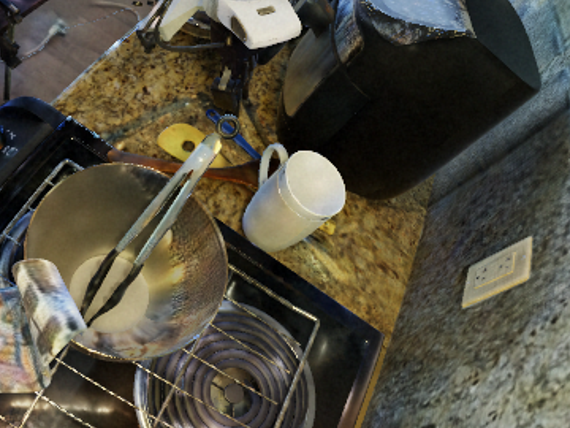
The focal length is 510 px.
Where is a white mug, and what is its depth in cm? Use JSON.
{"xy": [268, 221], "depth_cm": 63.7}
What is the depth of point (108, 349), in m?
0.510
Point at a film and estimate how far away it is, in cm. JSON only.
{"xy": [428, 3], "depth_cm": 56.3}
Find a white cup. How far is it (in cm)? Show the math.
Location: (306, 186)
Edges: (287, 161), (337, 212)
Size in pixels = sqrt((337 - 287)^2 + (212 - 161)^2) = 71 px
Physical size ≈ 9.1 cm
Depth = focal length * physical size / size in pixels = 510 * 9.1 / 71 = 65.4 cm
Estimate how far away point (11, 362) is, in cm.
46.9
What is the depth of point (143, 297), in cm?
56.8
